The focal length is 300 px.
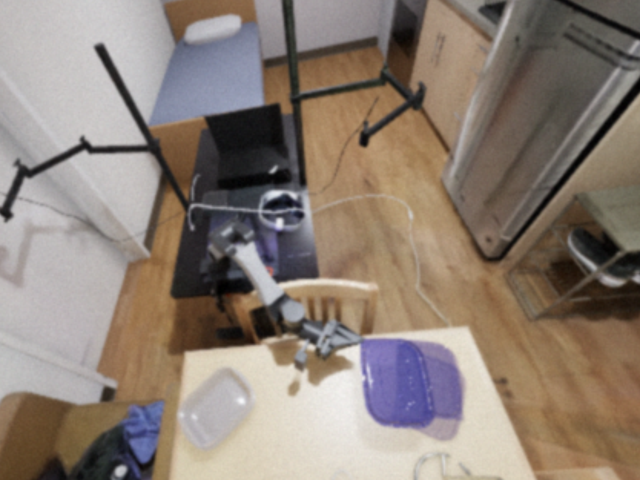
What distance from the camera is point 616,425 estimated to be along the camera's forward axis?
155.4 centimetres

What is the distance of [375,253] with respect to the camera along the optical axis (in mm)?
2139

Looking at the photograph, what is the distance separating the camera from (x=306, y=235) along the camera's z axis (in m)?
1.283

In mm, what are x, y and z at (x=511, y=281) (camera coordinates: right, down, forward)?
(1050, 268, 2015)

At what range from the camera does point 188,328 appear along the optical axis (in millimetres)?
1756

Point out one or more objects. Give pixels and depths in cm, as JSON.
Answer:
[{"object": "clear plastic container", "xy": [215, 404], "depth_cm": 78.6}, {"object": "metal paper towel holder", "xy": [471, 477], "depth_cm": 60.5}, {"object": "wooden chair", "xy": [298, 289], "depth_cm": 97.5}, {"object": "purple lid", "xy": [398, 391], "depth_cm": 74.3}]

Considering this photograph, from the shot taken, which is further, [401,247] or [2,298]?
[401,247]

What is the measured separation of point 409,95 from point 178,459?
1.282 m

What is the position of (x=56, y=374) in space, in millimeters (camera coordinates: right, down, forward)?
(-1233, 628, 1116)

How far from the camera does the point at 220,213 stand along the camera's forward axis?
53.29 inches

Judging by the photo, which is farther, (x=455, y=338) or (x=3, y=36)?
(x=3, y=36)

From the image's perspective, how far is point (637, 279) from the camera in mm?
1534

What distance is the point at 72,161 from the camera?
142.8 cm

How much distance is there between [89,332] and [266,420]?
1.463 metres

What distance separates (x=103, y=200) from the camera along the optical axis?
1645 mm

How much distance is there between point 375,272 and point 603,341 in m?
1.126

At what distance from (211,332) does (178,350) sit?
225 mm
